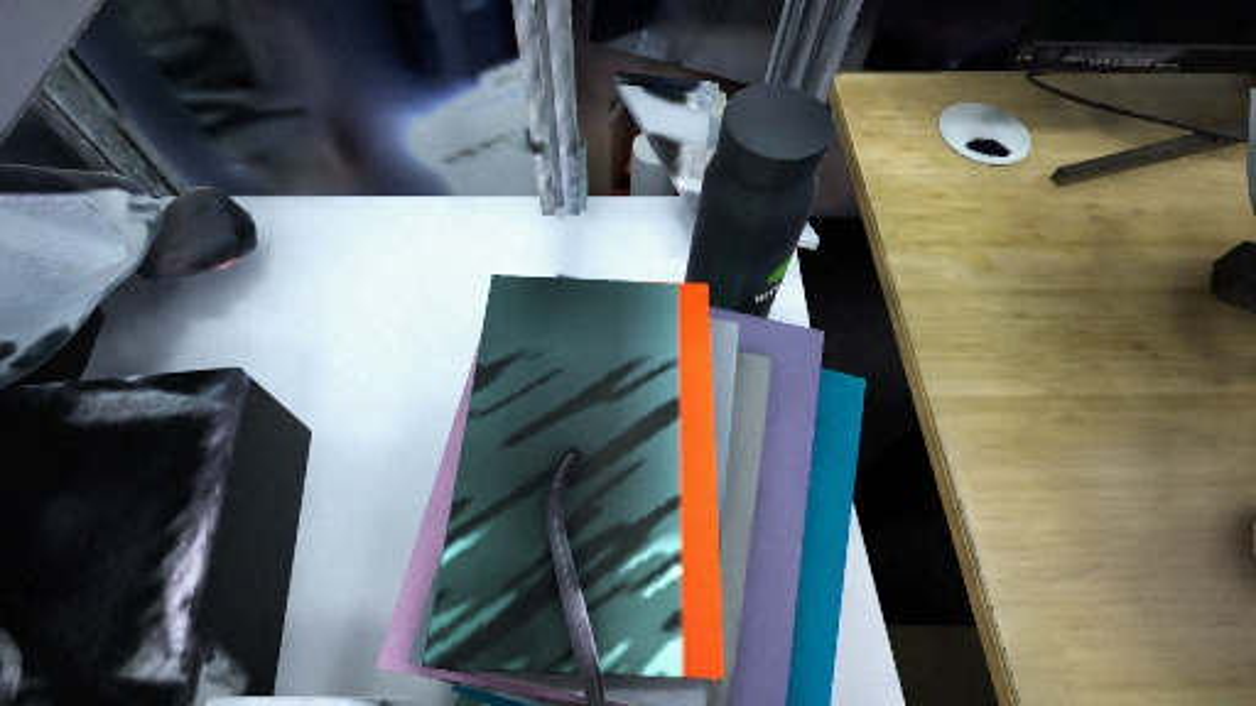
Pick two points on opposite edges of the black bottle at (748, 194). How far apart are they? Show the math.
Physical size ≈ 7.4 cm
Endpoints: (702, 180), (809, 213)
Apparent size = √((809 - 702)² + (213 - 180)²) = 112 px
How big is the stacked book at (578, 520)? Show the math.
Physical size ≈ 22.1 cm
Endpoints: (572, 673), (588, 279)
Apparent size = √((588 - 572)² + (673 - 279)²) = 394 px
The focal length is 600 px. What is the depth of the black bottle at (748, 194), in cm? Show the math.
Distance = focal length · physical size / apparent size = 600 · 7.4 / 112 = 39.6 cm
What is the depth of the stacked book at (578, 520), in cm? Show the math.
Distance = focal length · physical size / apparent size = 600 · 22.1 / 394 = 33.7 cm
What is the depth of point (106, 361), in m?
0.53
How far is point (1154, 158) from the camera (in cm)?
59.9
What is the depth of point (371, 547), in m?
0.46
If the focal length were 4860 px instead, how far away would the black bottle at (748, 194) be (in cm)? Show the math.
Distance = focal length · physical size / apparent size = 4860 · 7.4 / 112 = 321.1 cm
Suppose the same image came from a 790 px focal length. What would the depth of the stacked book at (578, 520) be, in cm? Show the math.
Distance = focal length · physical size / apparent size = 790 · 22.1 / 394 = 44.3 cm
